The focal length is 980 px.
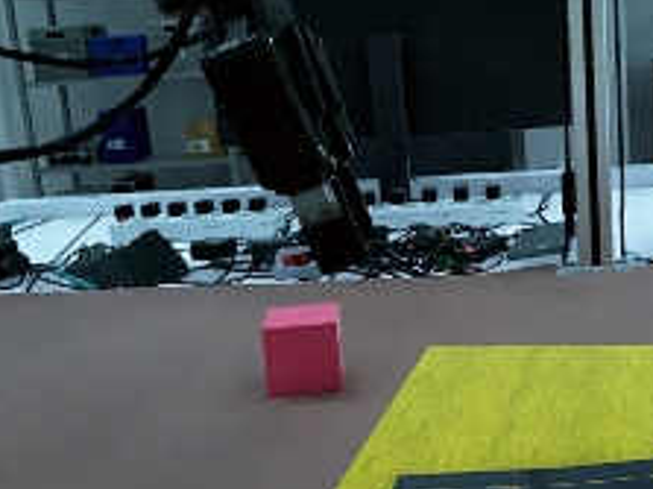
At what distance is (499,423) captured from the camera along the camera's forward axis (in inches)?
20.13

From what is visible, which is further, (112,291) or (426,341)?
(112,291)

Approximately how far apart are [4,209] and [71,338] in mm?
948

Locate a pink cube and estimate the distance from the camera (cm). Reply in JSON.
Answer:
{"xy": [300, 329], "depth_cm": 81.8}

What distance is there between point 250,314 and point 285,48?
2.325 ft

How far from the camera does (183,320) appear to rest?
3.628 feet

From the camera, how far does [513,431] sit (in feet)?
1.634

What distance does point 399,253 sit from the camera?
1.312 m

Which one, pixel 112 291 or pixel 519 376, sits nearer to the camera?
pixel 519 376

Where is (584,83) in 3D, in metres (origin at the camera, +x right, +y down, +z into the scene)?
(0.283, -0.177, 1.055)

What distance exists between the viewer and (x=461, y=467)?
0.465 m

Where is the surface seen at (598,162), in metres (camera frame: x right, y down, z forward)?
(0.304, -0.092, 1.070)

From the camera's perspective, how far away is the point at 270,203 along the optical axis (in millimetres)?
1839

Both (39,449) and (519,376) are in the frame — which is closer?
(519,376)

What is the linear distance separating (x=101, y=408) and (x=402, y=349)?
27.2 centimetres

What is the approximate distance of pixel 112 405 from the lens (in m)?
0.860

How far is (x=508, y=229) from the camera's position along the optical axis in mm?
1448

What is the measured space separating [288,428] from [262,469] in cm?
7.2
